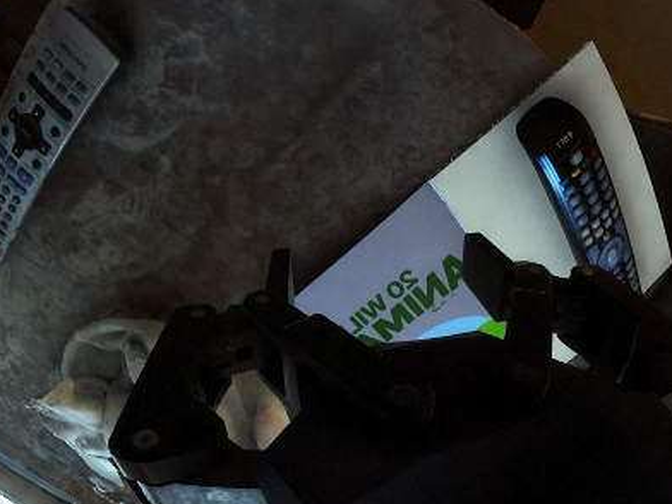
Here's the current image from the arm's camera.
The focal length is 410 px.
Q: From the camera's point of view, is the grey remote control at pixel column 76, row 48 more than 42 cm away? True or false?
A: False.
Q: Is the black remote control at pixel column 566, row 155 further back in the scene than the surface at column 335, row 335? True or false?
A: True.
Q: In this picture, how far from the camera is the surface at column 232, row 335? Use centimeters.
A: 11.1 cm.
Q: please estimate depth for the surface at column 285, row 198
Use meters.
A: 0.244 m.
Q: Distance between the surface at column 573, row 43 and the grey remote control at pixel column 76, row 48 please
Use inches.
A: 37.8 in.
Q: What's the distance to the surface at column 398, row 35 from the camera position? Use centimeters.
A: 20.8 cm.
